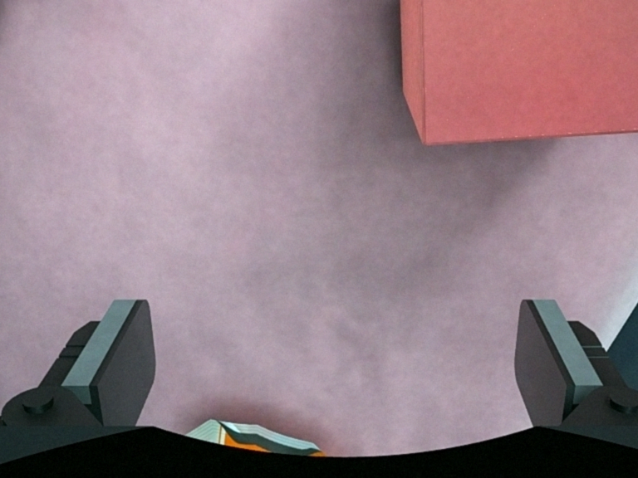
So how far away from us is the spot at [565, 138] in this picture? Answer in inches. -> 10.2 inches.
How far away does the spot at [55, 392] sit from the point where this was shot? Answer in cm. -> 13.2 centimetres.
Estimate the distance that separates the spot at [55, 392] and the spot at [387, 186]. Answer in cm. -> 15.9 centimetres.
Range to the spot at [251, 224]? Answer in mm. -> 274 millimetres.
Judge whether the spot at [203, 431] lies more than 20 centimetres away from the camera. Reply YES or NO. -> YES.
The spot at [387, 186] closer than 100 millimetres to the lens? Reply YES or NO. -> NO.
